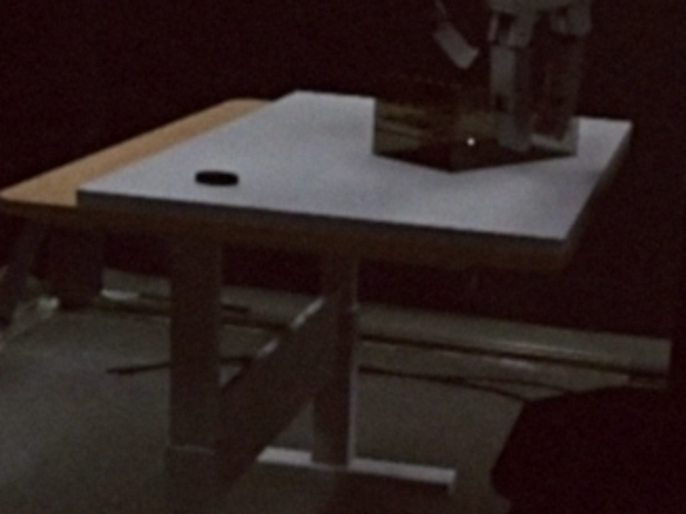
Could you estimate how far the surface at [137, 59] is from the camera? 3.47 m.
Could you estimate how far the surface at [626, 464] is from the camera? 1.86 m.
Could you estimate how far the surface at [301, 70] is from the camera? 3.38 m.
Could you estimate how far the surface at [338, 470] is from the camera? 2.44 m.
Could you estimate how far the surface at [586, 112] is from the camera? 3.19 m.
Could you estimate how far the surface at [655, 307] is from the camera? 3.26 m.
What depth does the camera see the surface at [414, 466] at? 2.46 m.
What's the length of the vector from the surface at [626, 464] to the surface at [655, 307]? 1.44 m.
